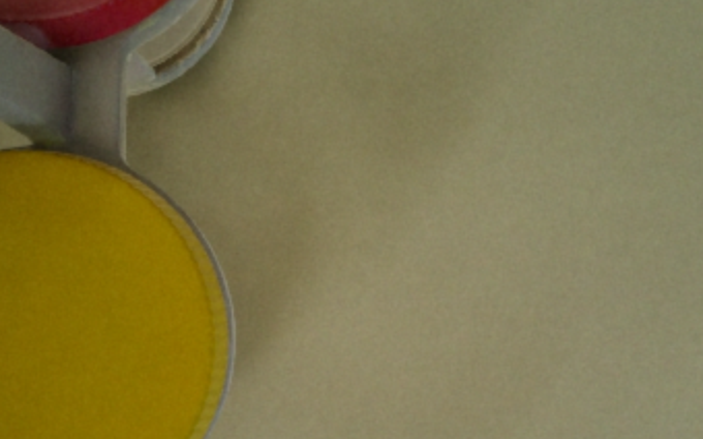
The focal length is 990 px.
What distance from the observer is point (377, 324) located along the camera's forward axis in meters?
0.316

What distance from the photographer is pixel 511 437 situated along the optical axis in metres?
0.313

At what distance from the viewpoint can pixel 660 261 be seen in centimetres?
32.1

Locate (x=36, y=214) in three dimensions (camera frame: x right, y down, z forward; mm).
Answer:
(-73, -1, 226)

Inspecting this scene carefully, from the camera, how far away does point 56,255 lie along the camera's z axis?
0.225 m

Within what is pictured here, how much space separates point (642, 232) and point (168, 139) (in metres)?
0.157

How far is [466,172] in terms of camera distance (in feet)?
1.058

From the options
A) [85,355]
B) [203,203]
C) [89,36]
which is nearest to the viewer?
[85,355]

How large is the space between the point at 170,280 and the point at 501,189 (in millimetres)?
135

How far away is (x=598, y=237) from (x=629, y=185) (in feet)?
0.065

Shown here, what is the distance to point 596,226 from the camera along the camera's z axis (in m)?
0.322

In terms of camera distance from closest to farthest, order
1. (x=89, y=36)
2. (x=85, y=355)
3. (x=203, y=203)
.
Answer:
(x=85, y=355) < (x=89, y=36) < (x=203, y=203)

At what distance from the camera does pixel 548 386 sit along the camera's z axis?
0.316 meters

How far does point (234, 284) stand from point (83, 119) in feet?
0.291

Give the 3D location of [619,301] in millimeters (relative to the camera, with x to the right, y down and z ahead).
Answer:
(87, 27, 319)

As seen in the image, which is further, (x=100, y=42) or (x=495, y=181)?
(x=495, y=181)

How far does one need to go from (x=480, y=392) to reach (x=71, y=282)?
0.145m

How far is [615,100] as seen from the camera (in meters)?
0.327

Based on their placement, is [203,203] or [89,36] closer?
[89,36]

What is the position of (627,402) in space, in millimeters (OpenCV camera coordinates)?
(89, 59, 316)

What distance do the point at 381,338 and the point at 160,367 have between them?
0.107m

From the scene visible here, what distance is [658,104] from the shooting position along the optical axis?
327 millimetres
